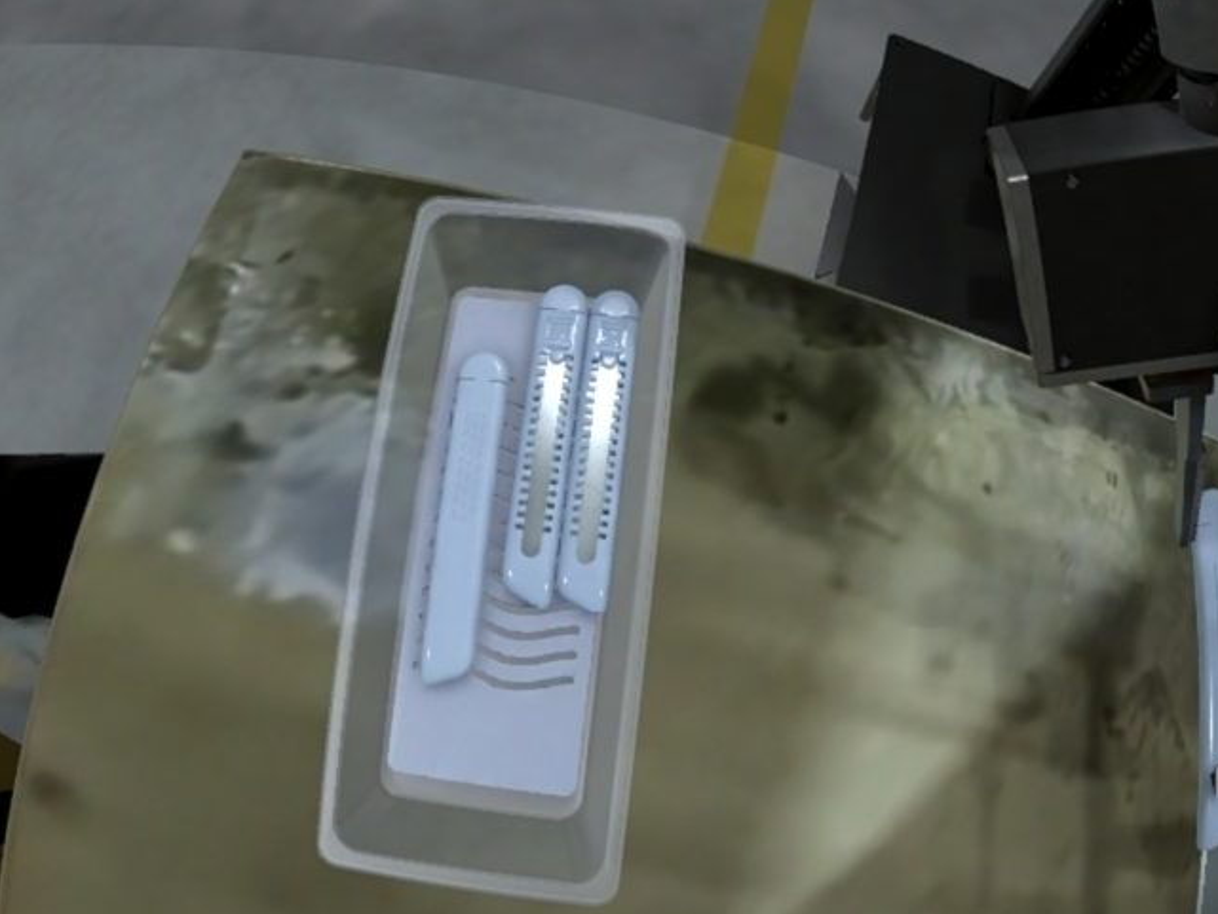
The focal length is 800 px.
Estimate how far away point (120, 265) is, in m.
1.219
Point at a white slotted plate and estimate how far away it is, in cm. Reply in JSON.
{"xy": [437, 721], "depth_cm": 35.1}
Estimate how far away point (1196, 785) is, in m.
0.354
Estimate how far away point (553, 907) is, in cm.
34.2
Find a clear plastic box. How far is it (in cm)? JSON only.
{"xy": [491, 249], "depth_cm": 36.2}
